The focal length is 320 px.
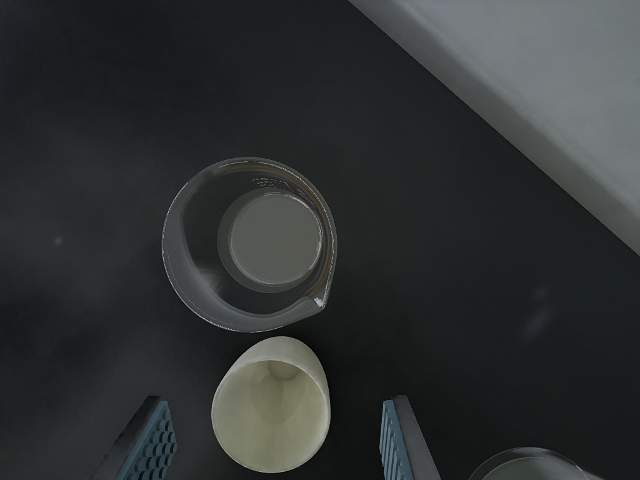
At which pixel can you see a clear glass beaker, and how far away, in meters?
(258, 260), 0.133 meters

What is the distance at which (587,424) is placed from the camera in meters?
0.157

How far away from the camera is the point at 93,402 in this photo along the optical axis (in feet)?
0.520

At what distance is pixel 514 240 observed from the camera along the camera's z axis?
0.154 metres

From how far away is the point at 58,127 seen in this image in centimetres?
15.3

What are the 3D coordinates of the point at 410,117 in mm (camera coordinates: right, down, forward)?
(43, -58, 152)

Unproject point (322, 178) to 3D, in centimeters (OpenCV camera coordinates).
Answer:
(0.1, -3.0, 15.3)

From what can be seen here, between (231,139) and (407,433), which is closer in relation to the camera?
(407,433)

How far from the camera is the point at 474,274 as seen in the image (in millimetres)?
155

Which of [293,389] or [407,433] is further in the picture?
[293,389]

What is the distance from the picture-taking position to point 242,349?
0.515 feet

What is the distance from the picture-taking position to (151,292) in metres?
0.156

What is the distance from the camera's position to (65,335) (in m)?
0.157

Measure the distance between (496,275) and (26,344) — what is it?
0.762 feet

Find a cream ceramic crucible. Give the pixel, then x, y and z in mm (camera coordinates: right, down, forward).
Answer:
(278, 389), at (-20, 71, 152)

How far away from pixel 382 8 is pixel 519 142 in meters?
0.105

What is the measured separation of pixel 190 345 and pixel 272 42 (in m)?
0.151

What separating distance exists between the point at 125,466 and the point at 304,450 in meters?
0.059

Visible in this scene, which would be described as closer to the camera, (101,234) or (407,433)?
(407,433)
